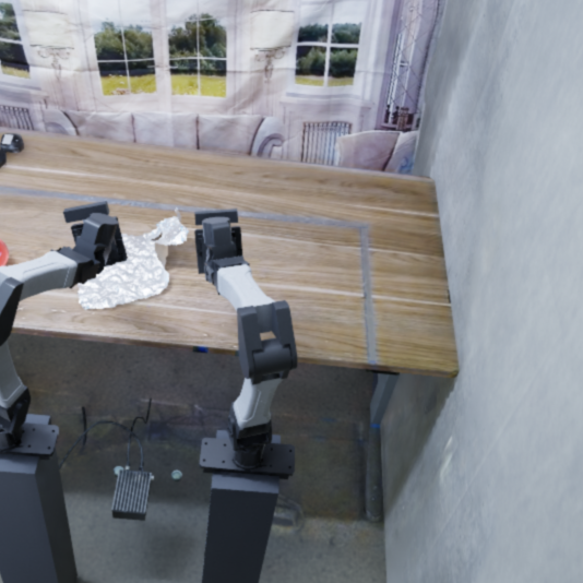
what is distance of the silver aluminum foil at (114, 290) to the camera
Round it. I'd say 2.0 m.
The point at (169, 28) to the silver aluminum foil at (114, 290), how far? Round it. Roughly 0.7 m.
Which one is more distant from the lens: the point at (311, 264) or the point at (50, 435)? The point at (311, 264) sits farther back.
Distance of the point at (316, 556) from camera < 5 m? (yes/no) yes
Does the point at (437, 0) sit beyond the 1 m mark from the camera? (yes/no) yes
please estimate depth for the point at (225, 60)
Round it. It's roughly 2.2 m from the lens.
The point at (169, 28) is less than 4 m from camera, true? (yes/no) yes
